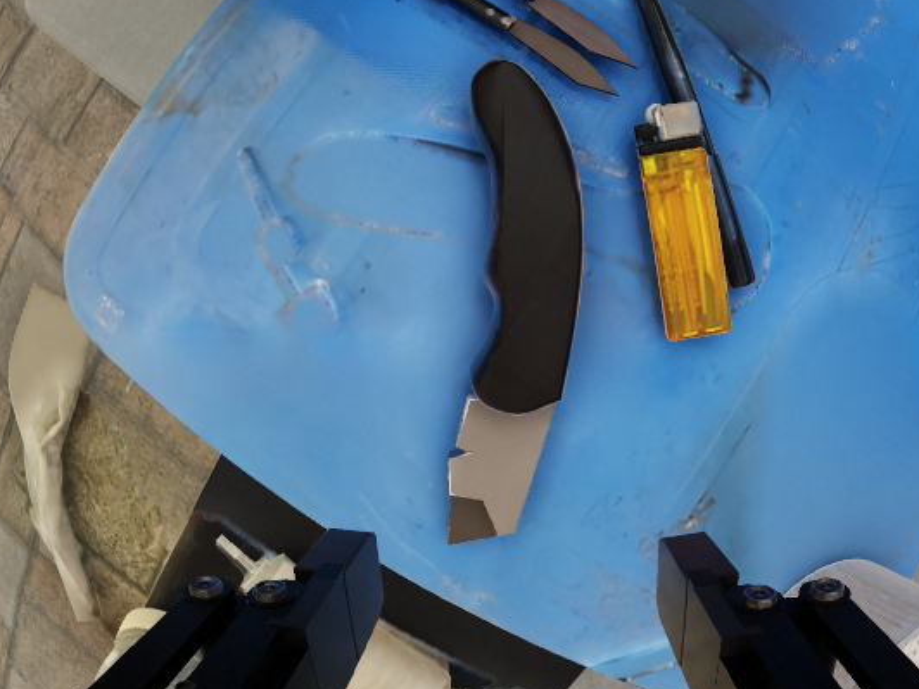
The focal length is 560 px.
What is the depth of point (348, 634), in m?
0.071
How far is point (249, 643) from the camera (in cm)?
5.2
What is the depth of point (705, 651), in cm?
6.1
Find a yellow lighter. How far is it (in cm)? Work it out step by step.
Position in the image: (672, 132)
Edge pixels: (664, 105), (701, 336)
Size in the image = √((701 − 664)² + (336 − 105)²) = 234 px
Actual size ≈ 8.1 cm
Depth = focal length × actual size ÷ size in the image = 560 × 8.1 ÷ 234 = 19.4 cm
